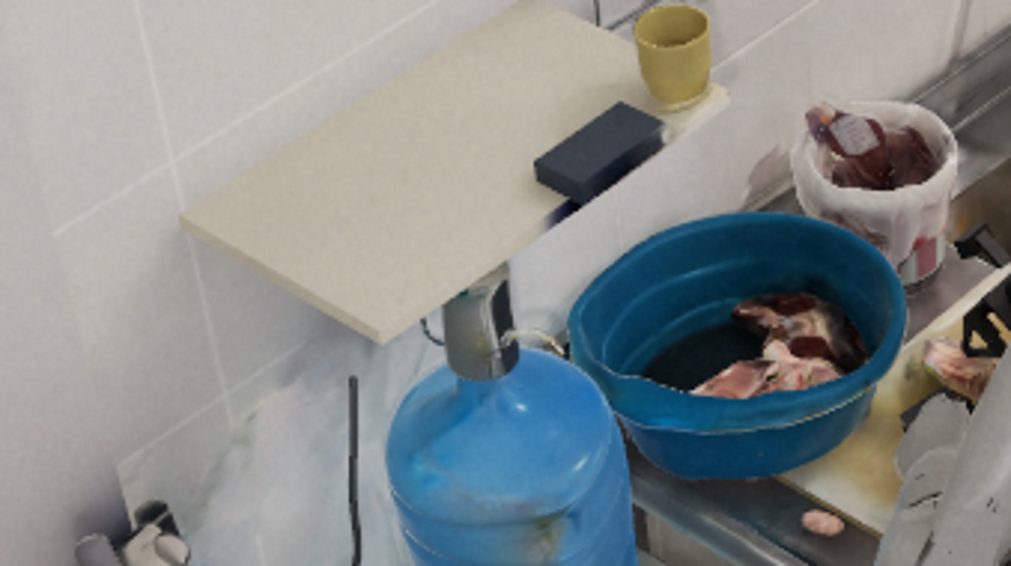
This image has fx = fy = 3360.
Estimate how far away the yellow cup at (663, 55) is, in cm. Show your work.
Actual size ~ 7.6 cm
Opposite edges: (638, 59), (709, 48)
Apparent size = sqrt((709 - 638)**2 + (59 - 48)**2) = 72 px
Distance from the camera = focal length * actual size / apparent size = 3360 * 7.6 / 72 = 354.7 cm
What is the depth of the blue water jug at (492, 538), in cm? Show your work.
Actual size ~ 26.0 cm
Opposite edges: (411, 561), (632, 499)
Apparent size = sqrt((632 - 411)**2 + (561 - 499)**2) = 230 px
Distance from the camera = focal length * actual size / apparent size = 3360 * 26.0 / 230 = 379.8 cm
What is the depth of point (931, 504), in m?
3.33
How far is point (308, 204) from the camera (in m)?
3.53
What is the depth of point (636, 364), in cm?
414.0
